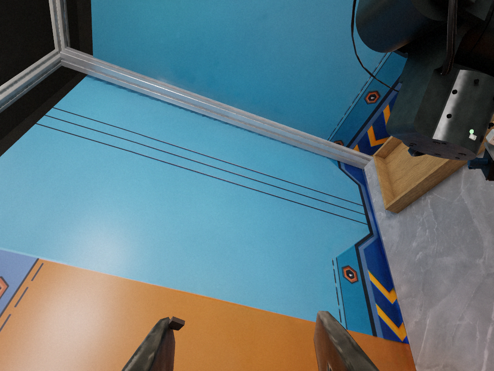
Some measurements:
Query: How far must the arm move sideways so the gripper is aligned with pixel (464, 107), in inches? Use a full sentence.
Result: Laterally, pixel (464, 107) lies away from the gripper tips by 6.9 in right.
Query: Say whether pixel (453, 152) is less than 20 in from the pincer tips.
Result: Yes.
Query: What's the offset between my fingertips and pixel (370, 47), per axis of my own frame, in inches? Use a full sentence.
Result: I can touch pixel (370, 47) with my fingertips by moving 4.9 in right, 2.8 in up and 9.0 in forward.
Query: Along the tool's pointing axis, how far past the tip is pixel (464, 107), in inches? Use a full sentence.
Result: The forward distance from the fingertips along the approach axis to pixel (464, 107) is 6.3 in.
